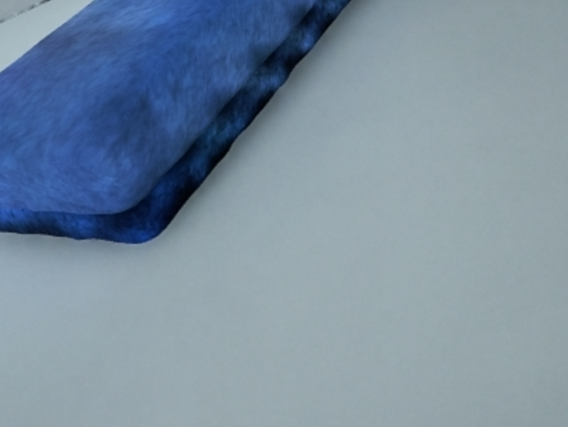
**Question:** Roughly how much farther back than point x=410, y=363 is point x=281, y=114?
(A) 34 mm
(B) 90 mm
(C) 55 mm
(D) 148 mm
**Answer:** C

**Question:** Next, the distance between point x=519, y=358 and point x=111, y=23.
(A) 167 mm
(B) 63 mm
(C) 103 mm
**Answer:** C

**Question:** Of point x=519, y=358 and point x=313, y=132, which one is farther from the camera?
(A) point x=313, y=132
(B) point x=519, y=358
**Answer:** A

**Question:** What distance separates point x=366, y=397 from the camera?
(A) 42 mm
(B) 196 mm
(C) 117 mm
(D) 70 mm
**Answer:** D

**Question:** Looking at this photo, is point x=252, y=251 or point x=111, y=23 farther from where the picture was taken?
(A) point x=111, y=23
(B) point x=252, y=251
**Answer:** A

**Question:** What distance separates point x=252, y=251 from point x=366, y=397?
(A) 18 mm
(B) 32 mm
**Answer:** B

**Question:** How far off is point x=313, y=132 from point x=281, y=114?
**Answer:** 12 mm

